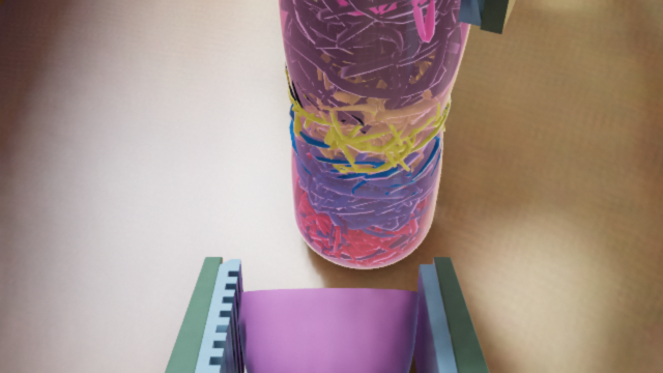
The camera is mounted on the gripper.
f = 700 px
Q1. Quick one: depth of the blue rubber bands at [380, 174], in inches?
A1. 5.6 inches from the camera.

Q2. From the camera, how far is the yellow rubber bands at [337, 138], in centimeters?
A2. Maybe 13.5 centimeters.

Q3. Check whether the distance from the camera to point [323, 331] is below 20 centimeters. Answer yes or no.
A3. Yes.

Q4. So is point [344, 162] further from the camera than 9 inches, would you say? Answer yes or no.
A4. No.

